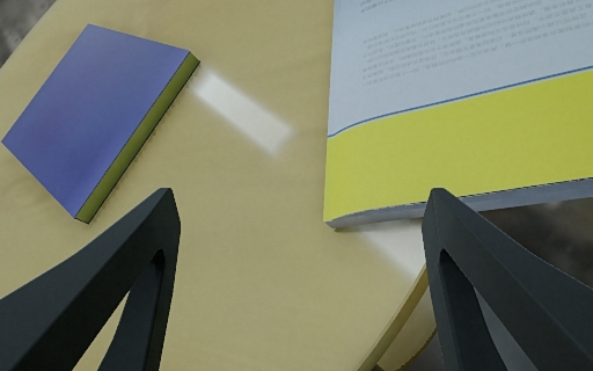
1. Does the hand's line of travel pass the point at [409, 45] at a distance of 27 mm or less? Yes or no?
no
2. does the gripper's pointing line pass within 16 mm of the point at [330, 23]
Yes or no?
no
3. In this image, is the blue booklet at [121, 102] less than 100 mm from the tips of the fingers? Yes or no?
no
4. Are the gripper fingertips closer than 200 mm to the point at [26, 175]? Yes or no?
no
